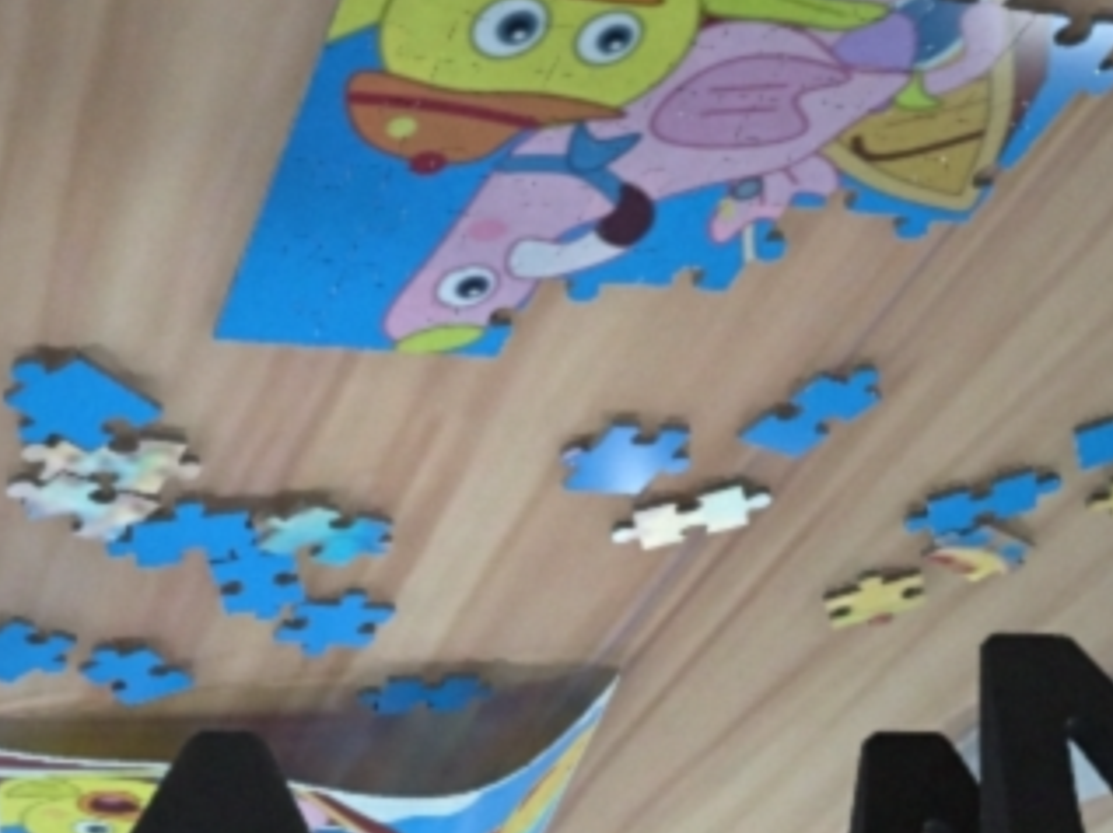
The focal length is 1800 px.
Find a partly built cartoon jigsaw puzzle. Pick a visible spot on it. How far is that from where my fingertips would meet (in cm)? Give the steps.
Where the fingertips would meet: at (226, 804), depth ≈ 11.3 cm
Partly built cartoon jigsaw puzzle: at (533, 138), depth ≈ 24.0 cm
Ahead = object depth − fingertip depth = 24.0 − 11.3 = 12.7 cm
Right of the fingertips ≈ 3.2 cm
Down from the fingertips ≈ -6.0 cm
Distance = √(ahead² + right² + down²) = √(12.7² + 3.2² + (-6.0)²) = 14.4 cm
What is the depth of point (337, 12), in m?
0.216
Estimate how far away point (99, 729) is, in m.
0.380
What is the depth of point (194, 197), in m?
0.244
